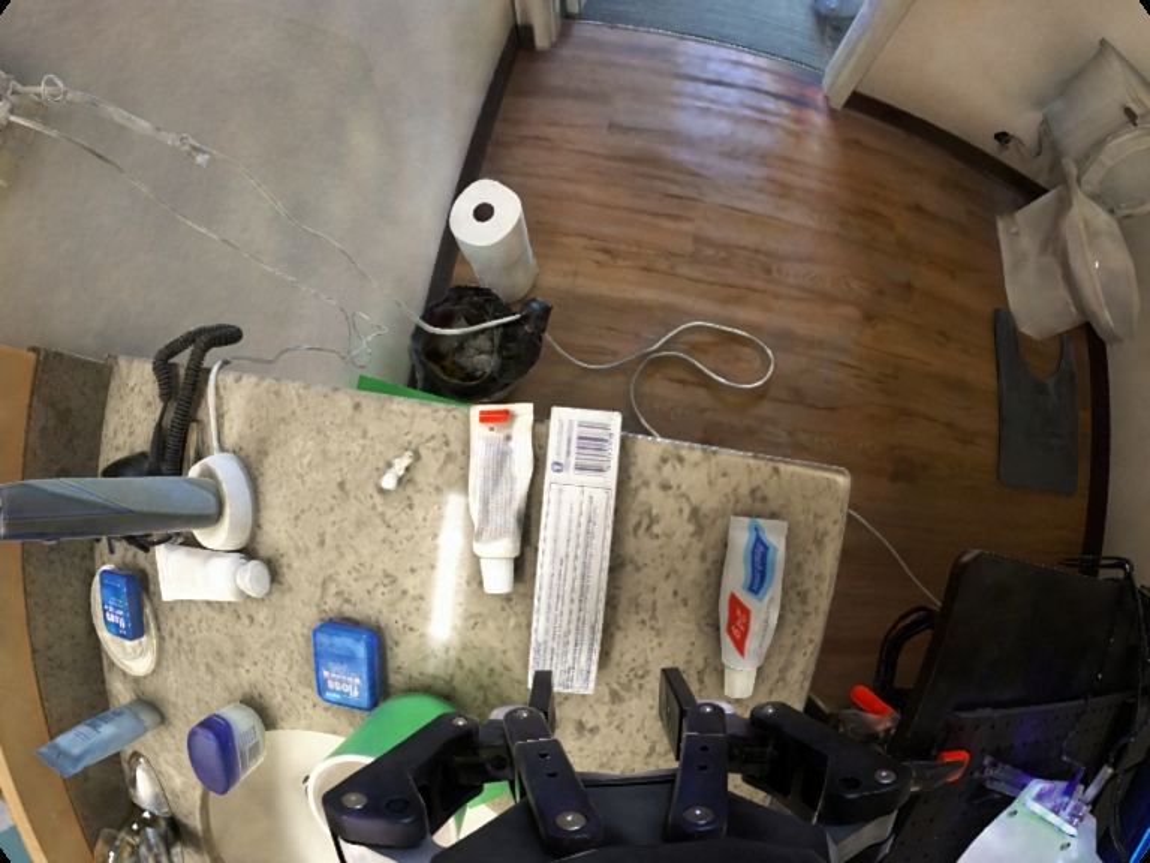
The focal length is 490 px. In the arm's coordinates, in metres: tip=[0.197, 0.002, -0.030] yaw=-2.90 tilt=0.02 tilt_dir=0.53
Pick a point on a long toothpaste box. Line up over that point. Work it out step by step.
Long toothpaste box: pixel (571, 441)
Going straight down, the gripper lands at: (600, 638)
Offset right in the image: about -0.015 m
Offset up in the image: about 0.102 m
Image right, in the arm's axes = (cos(yaw), sin(yaw)) = (cos(-2.90), sin(-2.90)) = (-0.971, -0.239)
Image up, in the arm's axes = (-sin(yaw), cos(yaw)) = (0.239, -0.971)
Move = offset right * image right + offset up * image up = -0.015 * (-0.971, -0.239) + 0.102 * (0.239, -0.971) = (0.039, -0.095) m
New position = tip + move = (0.197, 0.002) + (0.039, -0.095) = (0.236, -0.093) m
Distance to move = sqrt(0.039^2 + (-0.095)^2) = 0.103 m
Lined up to begin with (within 0.02 m)? 0.103 >= 0.02, so no
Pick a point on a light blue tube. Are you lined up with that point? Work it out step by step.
Light blue tube: pixel (129, 727)
Going straight down, the gripper lands at: (600, 638)
Offset right in the image: about -0.350 m
Offset up in the image: about -0.119 m
Image right, in the arm's axes = (cos(yaw), sin(yaw)) = (cos(-2.90), sin(-2.90)) = (-0.971, -0.239)
Image up, in the arm's axes = (-sin(yaw), cos(yaw)) = (0.239, -0.971)
Move = offset right * image right + offset up * image up = -0.350 * (-0.971, -0.239) + (-0.119) * (0.239, -0.971) = (0.311, 0.199) m
New position = tip + move = (0.197, 0.002) + (0.311, 0.199) = (0.508, 0.201) m
Distance to move = sqrt(0.311^2 + 0.199^2) = 0.369 m
Lined up (within 0.02 m)? 0.369 >= 0.02, so no
